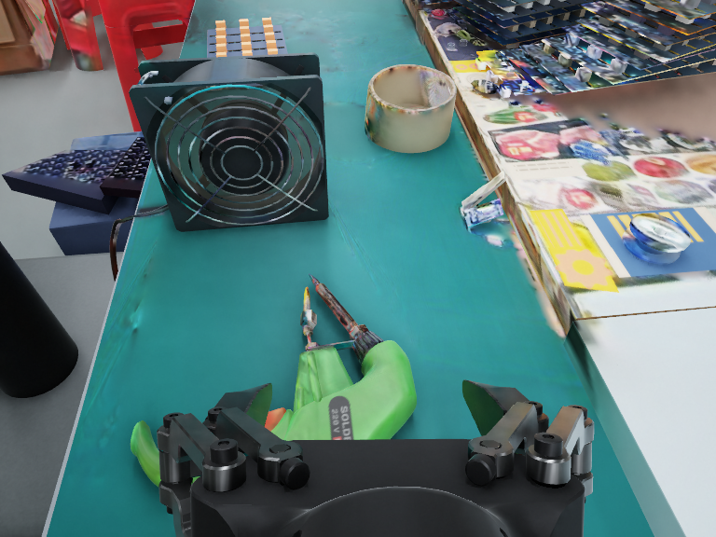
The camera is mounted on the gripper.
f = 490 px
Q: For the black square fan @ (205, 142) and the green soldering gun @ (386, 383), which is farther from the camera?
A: black square fan
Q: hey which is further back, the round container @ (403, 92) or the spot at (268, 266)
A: round container @ (403, 92)
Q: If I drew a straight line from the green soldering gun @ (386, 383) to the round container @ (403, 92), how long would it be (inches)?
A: 13.3
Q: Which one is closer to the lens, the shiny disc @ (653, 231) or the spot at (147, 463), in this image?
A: spot at (147, 463)
